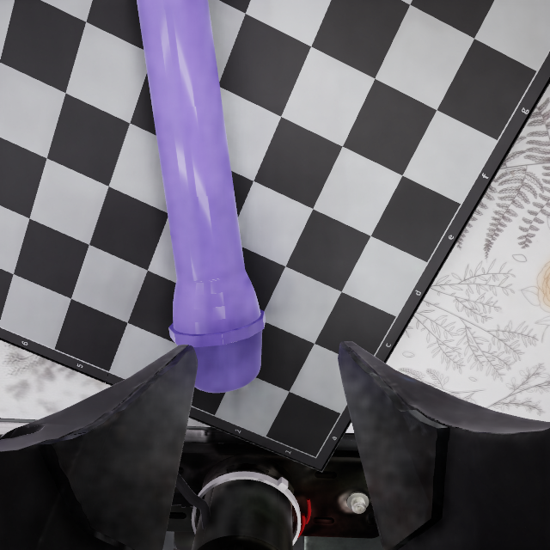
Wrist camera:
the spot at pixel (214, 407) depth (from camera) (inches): 9.4
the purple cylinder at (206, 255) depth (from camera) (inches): 6.8
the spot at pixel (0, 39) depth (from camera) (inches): 7.5
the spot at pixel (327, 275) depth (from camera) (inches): 8.5
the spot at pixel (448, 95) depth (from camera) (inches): 7.5
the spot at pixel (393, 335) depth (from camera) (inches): 8.8
